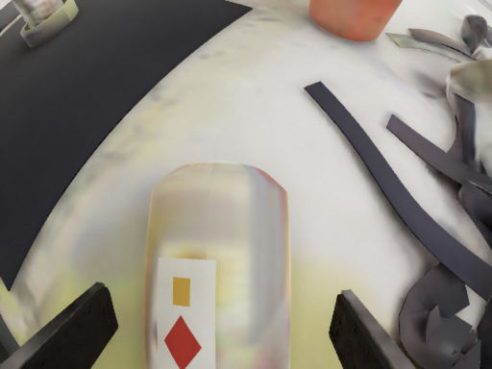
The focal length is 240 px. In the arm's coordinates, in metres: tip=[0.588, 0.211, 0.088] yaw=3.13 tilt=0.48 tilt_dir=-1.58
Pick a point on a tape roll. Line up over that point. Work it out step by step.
Tape roll: pixel (67, 13)
Going straight down, the gripper lands at: (226, 305)
Error right in the image ≈ -0.254 m
Error up in the image ≈ 0.333 m
Image right, in the arm's axes = (cos(yaw), sin(yaw)) = (cos(3.13), sin(3.13)) = (-1.000, 0.012)
Image up, in the arm's axes = (-sin(yaw), cos(yaw)) = (-0.012, -1.000)
Move = error right × image right + error up × image up = -0.254 × (-1.000, 0.012) + 0.333 × (-0.012, -1.000) = (0.250, -0.336) m
Goal = tip + move = (0.588, 0.211) + (0.250, -0.336) = (0.838, -0.125) m
Distance to move = √(0.250² + (-0.336)²) = 0.419 m
Lined up already (within 0.02 m)? 0.419 ≥ 0.02, so no
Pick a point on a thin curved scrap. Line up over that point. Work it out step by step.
Thin curved scrap: pixel (398, 39)
Going straight down, the gripper lands at: (226, 305)
Error right in the image ≈ 0.188 m
Error up in the image ≈ 0.250 m
Image right, in the arm's axes = (cos(yaw), sin(yaw)) = (cos(3.13), sin(3.13)) = (-1.000, 0.012)
Image up, in the arm's axes = (-sin(yaw), cos(yaw)) = (-0.012, -1.000)
Move = error right × image right + error up × image up = 0.188 × (-1.000, 0.012) + 0.250 × (-0.012, -1.000) = (-0.191, -0.248) m
Goal = tip + move = (0.588, 0.211) + (-0.191, -0.248) = (0.397, -0.037) m
Distance to move = √((-0.191)² + (-0.248)²) = 0.313 m
Lined up already (within 0.02 m)? 0.313 ≥ 0.02, so no
